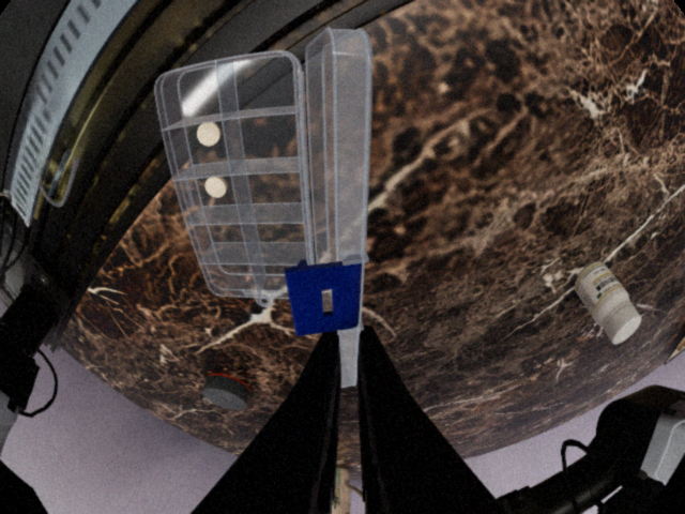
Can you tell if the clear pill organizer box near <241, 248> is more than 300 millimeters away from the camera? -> no
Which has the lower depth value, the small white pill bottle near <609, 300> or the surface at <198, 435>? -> small white pill bottle near <609, 300>
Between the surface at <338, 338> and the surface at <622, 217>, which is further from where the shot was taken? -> surface at <622, 217>
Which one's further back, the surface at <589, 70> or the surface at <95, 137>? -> surface at <95, 137>
